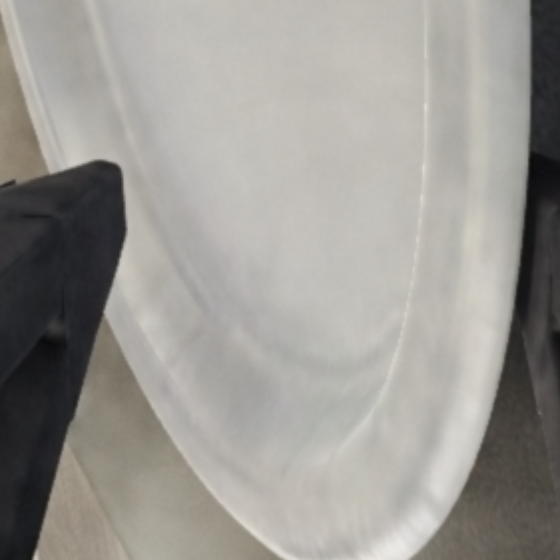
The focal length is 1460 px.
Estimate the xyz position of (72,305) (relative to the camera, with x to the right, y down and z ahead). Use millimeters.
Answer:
(-21, 3, 146)

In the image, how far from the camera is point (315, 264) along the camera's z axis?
0.25 metres

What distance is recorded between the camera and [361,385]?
0.767 feet

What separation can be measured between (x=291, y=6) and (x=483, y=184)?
9.1cm

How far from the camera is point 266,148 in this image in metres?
0.26

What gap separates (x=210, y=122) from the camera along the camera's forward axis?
287 millimetres

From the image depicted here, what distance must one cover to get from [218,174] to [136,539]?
0.20 meters

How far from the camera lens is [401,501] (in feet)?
0.63

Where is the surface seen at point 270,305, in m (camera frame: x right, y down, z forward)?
(-0.002, 0.005, 0.280)

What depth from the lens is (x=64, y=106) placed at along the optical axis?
347 mm

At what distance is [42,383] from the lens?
5.57 inches

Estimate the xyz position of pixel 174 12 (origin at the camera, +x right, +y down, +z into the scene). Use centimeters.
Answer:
(-2.1, -5.4, 29.0)

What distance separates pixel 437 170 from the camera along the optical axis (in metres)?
0.15

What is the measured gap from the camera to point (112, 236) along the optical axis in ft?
0.53

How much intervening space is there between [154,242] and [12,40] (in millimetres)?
72
